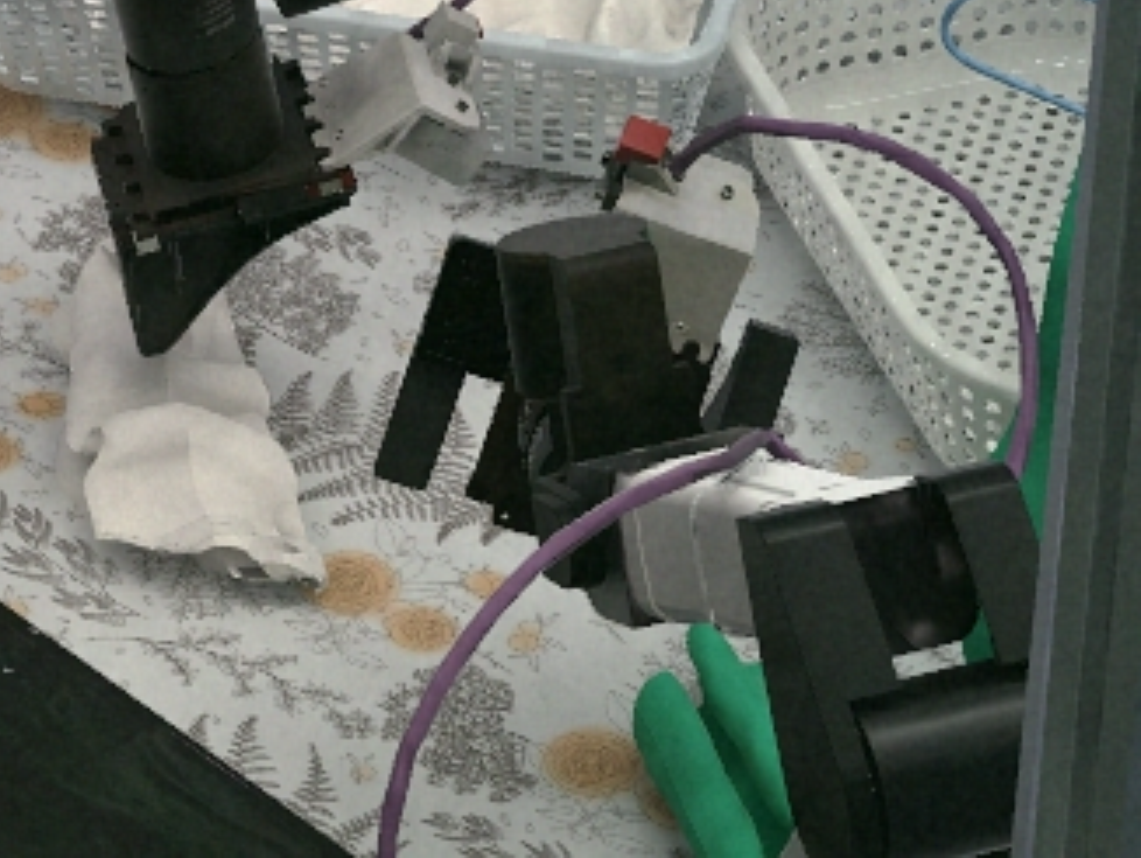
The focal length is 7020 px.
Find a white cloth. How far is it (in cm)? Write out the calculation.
Position in the image: (148, 467)
Edges: (52, 467), (268, 395)
Span in the image = sqrt((268 - 52)^2 + (467 - 395)^2) = 228 px
Physical span ≈ 9.7 cm
Depth = focal length * physical span / span in the image = 7020 * 9.7 / 228 = 298.7 cm
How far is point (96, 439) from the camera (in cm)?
295.2
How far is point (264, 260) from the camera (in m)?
3.094
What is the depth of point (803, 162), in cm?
300.0
